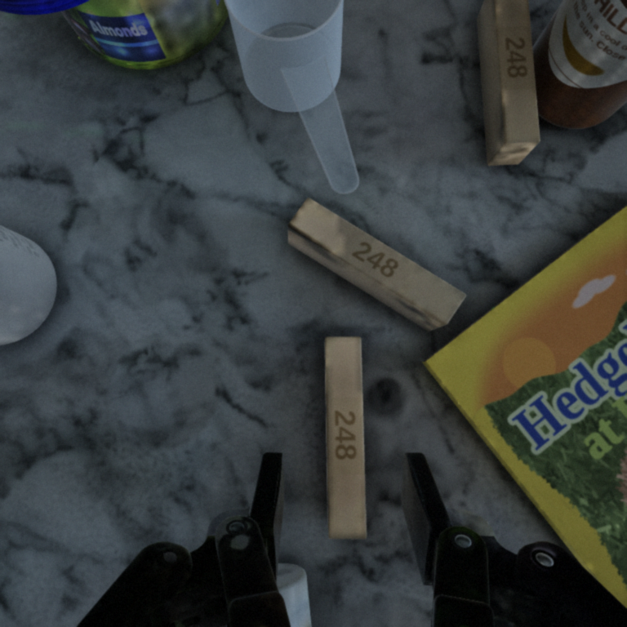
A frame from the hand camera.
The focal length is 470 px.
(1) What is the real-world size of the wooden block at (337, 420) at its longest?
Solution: Maybe 7.5 centimetres.
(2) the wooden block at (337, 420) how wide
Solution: Around 1.5 centimetres across.
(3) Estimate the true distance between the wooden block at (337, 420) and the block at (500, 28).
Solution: Around 17.8 centimetres, point to point.
